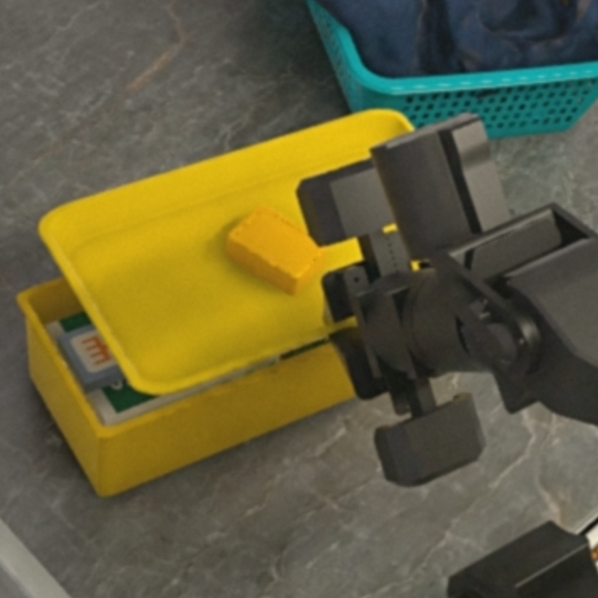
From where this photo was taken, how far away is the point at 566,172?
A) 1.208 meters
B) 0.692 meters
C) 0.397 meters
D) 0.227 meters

A

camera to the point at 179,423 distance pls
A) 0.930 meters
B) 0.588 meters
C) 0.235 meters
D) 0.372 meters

A

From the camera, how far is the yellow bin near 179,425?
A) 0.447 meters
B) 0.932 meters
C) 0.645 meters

B

